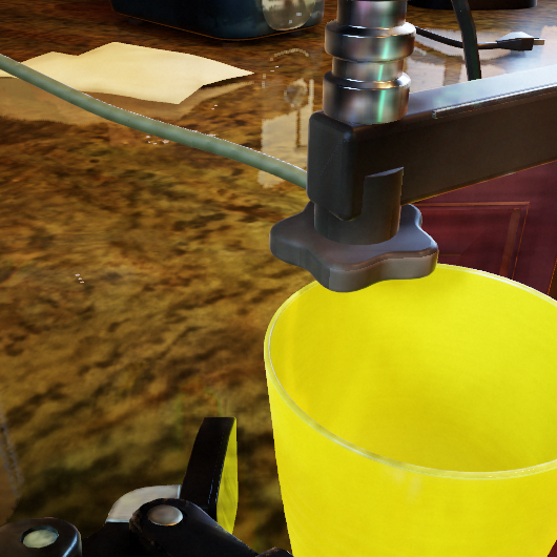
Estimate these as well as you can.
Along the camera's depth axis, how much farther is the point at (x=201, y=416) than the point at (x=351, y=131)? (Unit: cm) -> 9.9 cm.
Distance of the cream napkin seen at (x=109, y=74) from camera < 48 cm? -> No.
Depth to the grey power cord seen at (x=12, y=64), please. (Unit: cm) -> 43.9 cm.
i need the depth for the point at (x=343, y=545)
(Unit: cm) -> 14.2 cm.
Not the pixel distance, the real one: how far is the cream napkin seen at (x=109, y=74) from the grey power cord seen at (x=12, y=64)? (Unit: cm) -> 17.7 cm.
